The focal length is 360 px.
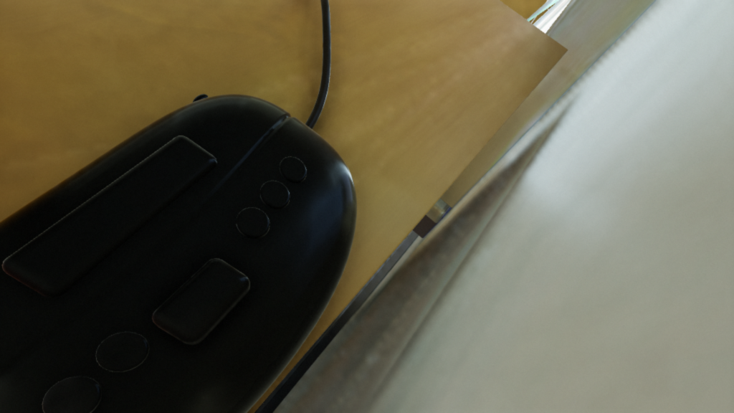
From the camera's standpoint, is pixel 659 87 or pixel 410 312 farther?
pixel 410 312

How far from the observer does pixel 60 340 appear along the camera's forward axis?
0.06 metres

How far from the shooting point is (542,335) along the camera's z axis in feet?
0.20

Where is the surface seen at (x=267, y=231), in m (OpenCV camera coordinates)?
(-0.023, 0.006, 0.080)

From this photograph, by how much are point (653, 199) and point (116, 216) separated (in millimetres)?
100

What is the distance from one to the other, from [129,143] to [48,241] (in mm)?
28

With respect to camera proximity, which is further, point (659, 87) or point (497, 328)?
point (659, 87)

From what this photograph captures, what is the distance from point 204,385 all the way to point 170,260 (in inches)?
0.98

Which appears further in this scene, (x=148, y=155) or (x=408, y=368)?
(x=408, y=368)

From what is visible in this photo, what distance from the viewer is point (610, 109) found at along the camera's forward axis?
13.6cm

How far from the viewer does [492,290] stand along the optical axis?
3.91 inches

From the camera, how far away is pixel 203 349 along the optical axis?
0.07m

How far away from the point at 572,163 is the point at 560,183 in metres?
0.01

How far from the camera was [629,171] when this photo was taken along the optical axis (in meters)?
0.08

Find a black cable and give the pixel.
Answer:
[327,47]

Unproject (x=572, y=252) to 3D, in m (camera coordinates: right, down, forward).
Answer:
(0.042, 0.010, 0.074)

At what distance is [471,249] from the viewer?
16.8cm

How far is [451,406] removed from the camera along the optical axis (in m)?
0.07
